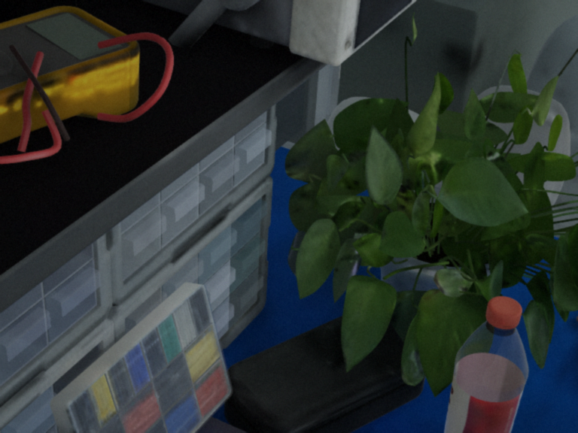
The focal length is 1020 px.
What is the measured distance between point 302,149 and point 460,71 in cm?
48.5

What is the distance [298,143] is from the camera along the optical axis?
1114 mm

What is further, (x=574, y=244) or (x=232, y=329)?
(x=232, y=329)

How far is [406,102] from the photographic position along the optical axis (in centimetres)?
115.8

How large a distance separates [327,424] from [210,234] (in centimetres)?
22.4

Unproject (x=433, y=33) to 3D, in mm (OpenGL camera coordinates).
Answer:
(213, 271, -1512)

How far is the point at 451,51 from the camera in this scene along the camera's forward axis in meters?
1.51

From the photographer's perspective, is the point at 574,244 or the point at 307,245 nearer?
the point at 574,244

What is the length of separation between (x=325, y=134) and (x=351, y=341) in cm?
23.2

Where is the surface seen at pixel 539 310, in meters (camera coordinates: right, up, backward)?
(0.259, -0.097, -1.056)

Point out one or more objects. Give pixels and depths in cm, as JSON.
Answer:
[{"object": "yellow meter", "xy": [59, 68], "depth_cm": 62.1}, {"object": "clear bottle", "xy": [497, 395], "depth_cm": 90.9}, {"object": "green potted plant", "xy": [480, 231], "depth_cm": 112.6}, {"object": "clear parts box", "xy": [181, 358], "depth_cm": 95.0}]

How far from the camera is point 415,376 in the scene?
3.358ft

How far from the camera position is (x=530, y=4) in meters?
1.71

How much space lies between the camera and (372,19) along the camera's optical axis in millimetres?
751

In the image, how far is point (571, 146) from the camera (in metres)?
1.55

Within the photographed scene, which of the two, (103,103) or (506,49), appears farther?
(506,49)

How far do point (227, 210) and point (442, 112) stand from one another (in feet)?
0.84

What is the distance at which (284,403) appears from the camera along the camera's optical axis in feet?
3.29
